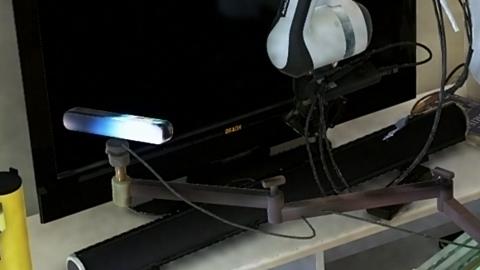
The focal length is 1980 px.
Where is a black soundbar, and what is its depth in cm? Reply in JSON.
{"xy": [171, 243], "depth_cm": 339.1}
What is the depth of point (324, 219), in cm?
351.3
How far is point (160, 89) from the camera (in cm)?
347.2
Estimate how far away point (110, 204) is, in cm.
361.1
